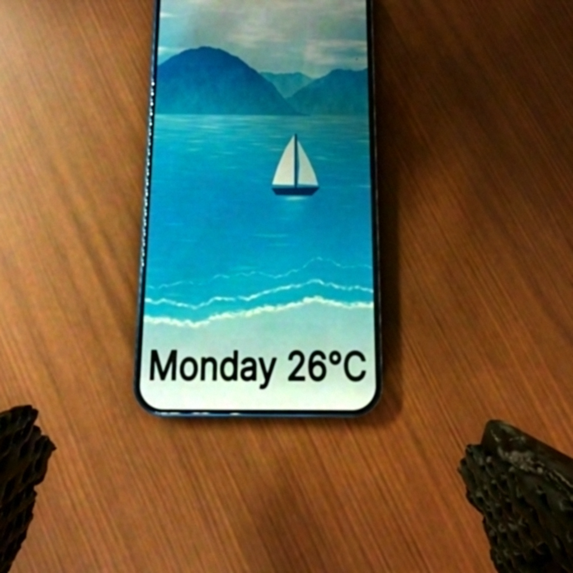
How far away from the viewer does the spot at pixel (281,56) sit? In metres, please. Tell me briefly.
0.162 m, roughly.
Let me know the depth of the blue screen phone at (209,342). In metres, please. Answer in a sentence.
The camera is 0.146 m from the blue screen phone at (209,342).
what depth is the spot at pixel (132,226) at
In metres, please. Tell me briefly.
Close to 0.159 m.
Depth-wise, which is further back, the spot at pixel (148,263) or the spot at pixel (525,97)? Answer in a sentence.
The spot at pixel (525,97) is further.
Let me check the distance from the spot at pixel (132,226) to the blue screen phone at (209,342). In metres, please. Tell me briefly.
0.049 m or so.
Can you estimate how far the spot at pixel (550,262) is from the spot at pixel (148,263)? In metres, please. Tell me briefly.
~0.138 m
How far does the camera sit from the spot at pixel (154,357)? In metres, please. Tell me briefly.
Looks like 0.145 m.
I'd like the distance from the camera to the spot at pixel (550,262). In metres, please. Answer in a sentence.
It's roughly 0.164 m from the lens.
